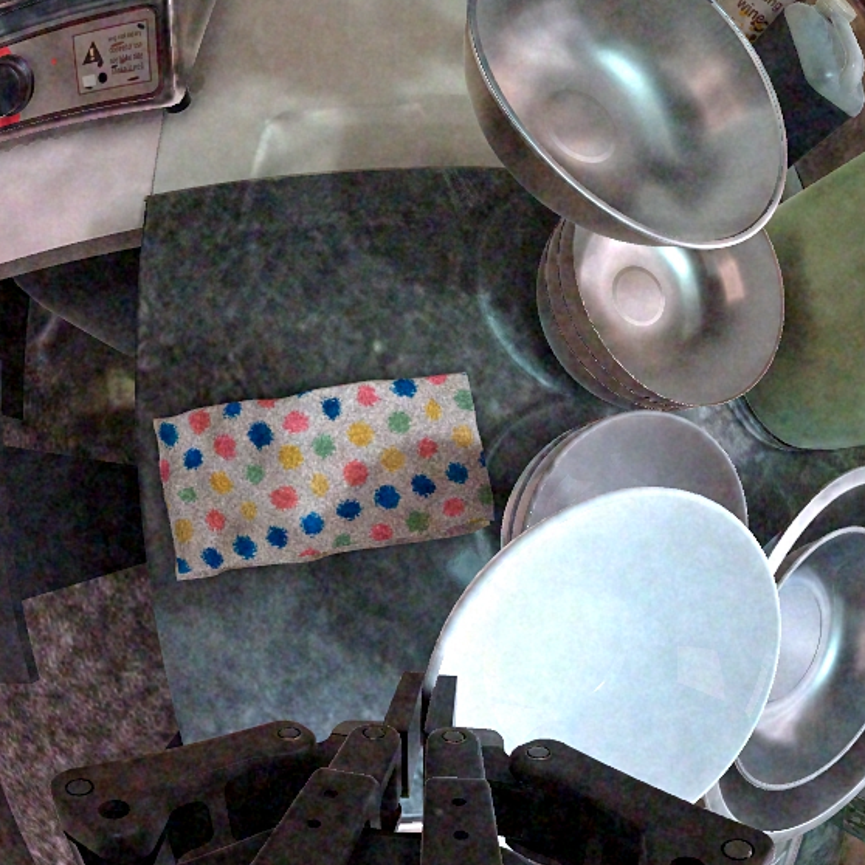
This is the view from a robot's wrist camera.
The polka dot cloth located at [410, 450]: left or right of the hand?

left

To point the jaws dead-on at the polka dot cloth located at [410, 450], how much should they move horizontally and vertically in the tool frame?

left 1.0 in / up 3.1 in

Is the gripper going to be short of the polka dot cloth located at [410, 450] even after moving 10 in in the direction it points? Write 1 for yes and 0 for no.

0

